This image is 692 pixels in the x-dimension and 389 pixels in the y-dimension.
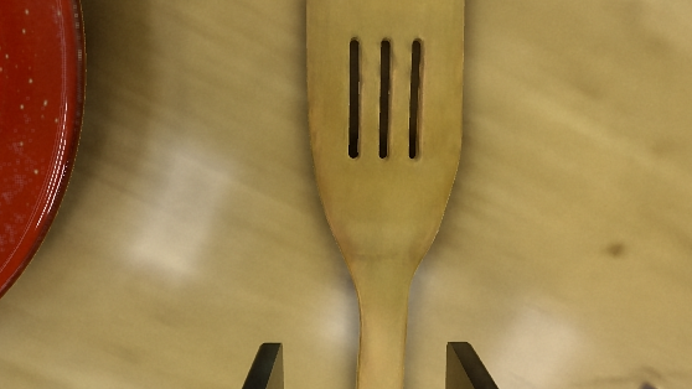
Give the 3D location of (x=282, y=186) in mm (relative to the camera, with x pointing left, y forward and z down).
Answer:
(26, 149, -3)

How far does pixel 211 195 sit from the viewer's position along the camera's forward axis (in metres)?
0.150

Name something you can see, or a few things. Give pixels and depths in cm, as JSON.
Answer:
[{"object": "wooden slotted spatula", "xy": [382, 248], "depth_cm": 14.2}]

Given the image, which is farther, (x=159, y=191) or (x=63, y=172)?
(x=159, y=191)

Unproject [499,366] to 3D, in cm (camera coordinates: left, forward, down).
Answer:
(-6.7, 15.9, 7.5)

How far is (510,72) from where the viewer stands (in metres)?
0.144

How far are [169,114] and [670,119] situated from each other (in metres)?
0.200

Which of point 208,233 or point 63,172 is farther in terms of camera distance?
point 208,233

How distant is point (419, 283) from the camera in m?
0.154

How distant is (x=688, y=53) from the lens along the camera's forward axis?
143 mm

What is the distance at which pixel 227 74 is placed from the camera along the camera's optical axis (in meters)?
0.144

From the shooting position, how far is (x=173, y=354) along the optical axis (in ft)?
0.519

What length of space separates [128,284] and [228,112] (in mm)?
85

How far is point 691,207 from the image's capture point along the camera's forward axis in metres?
0.151

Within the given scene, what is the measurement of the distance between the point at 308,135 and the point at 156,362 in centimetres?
11.9

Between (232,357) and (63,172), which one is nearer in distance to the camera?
(63,172)

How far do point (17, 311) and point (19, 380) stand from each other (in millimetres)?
32

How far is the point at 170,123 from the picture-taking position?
0.480 ft
